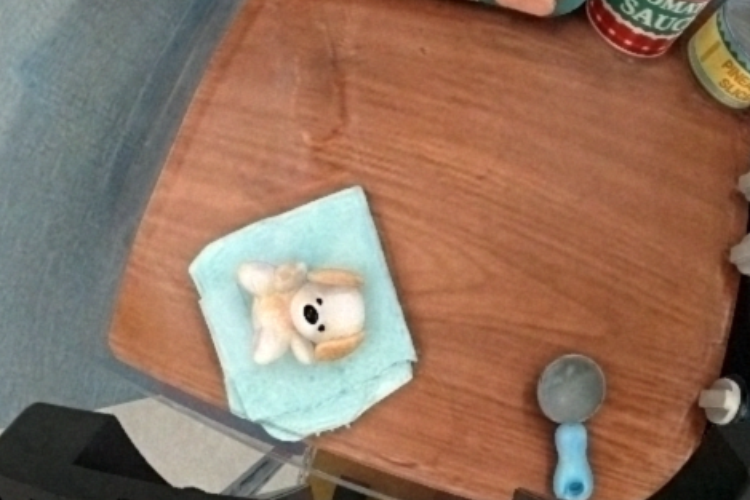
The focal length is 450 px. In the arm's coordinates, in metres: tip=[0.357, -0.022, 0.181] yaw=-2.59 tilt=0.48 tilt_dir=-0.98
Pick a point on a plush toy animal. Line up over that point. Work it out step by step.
Plush toy animal: pixel (331, 296)
Where the gripper would land: (416, 438)
Gap right in the picture: about -0.042 m
Gap up in the picture: about 0.075 m
Picture right, in the arm's axes = (cos(yaw), sin(yaw)) = (cos(-2.59), sin(-2.59)) = (-0.852, -0.524)
Picture up, in the arm's axes = (-sin(yaw), cos(yaw)) = (0.524, -0.852)
Move = gap right * picture right + gap up * picture up = -0.042 * (-0.852, -0.524) + 0.075 * (0.524, -0.852) = (0.075, -0.042) m
New position = tip + move = (0.357, -0.022) + (0.075, -0.042) = (0.432, -0.064) m
Length of the move = sqrt(0.075^2 + (-0.042)^2) = 0.086 m
Lined up before moving (within 0.02 m)? 0.086 >= 0.02, so no
